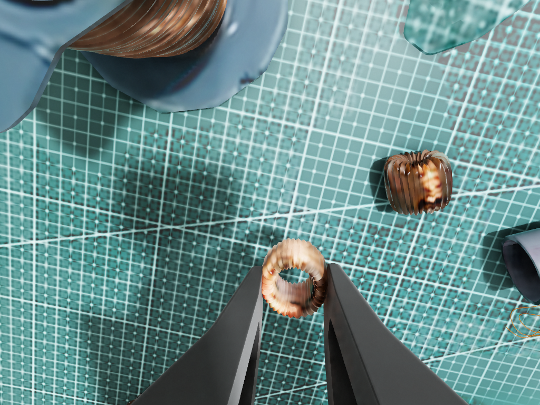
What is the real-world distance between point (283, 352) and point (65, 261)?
0.334 ft

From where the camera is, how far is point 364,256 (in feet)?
0.51

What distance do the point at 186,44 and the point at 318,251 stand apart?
0.07 meters

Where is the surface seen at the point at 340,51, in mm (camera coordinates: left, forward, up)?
(-24, 130, 51)

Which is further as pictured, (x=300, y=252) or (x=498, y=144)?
(x=498, y=144)

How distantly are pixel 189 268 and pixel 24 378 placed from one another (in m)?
0.10

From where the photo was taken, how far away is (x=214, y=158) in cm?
14.5

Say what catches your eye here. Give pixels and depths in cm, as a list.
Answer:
- copper coil (301, 254): 10.1 cm

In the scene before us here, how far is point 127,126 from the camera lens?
0.14 meters

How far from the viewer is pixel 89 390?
18.5 centimetres

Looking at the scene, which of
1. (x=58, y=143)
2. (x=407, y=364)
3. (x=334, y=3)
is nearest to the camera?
(x=407, y=364)

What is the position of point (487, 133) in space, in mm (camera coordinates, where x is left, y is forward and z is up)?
(-77, 137, 24)

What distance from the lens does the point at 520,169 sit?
0.14 m

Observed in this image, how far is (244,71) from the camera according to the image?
0.433 feet

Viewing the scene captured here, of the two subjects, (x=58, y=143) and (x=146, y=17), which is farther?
(x=58, y=143)

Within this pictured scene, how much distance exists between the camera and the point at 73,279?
0.543 feet

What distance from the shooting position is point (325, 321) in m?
0.11

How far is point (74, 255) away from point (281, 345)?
9.7cm
